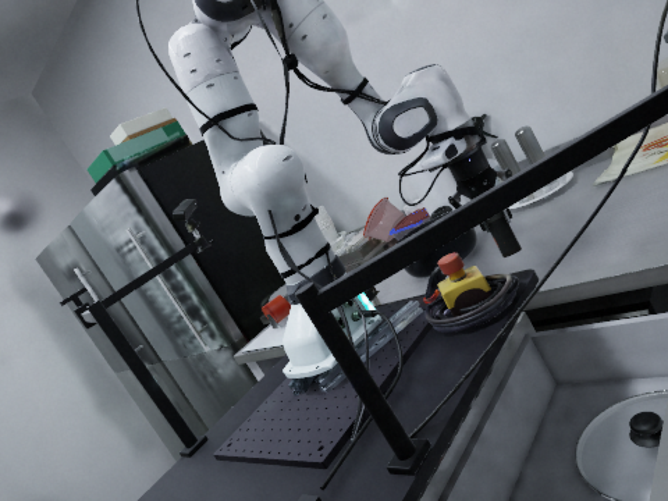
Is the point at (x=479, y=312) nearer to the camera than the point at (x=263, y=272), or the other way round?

point at (x=479, y=312)

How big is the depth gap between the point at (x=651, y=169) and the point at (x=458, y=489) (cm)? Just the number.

52.4

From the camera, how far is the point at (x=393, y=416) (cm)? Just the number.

61.1

